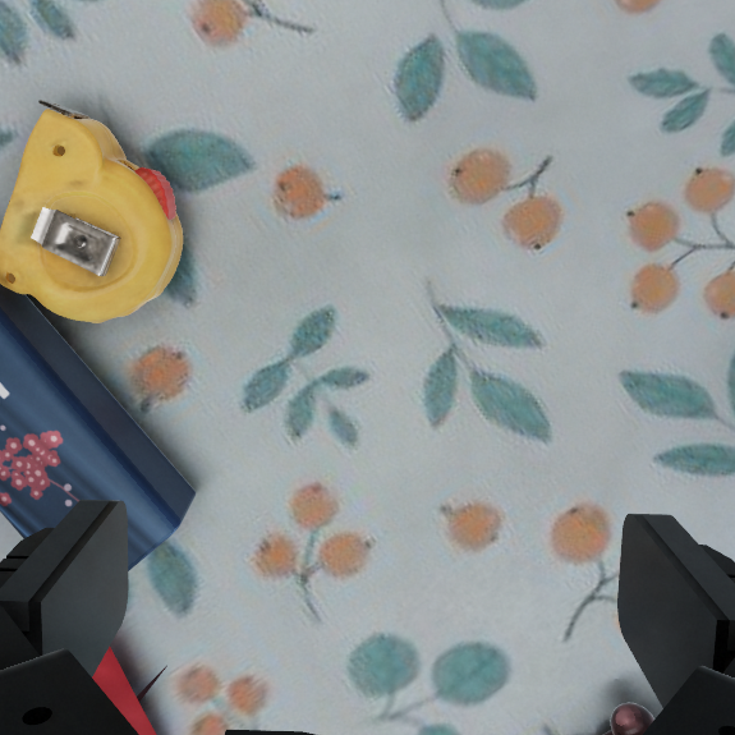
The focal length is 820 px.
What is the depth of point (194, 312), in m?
0.357
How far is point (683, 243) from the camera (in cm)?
35.0
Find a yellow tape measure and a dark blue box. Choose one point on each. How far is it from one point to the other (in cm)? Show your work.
Yellow tape measure: pixel (65, 203), depth: about 31.7 cm
Dark blue box: pixel (28, 389), depth: about 31.8 cm
Gap in the image plane: about 7.4 cm
Depth gap = 31.8 - 31.7 = 0.1 cm
Straight-line distance = sqrt(gap in the image plane^2 + depth gap^2) = sqrt(7.4^2 + 0.1^2) = 7.4 cm
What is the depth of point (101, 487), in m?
0.323
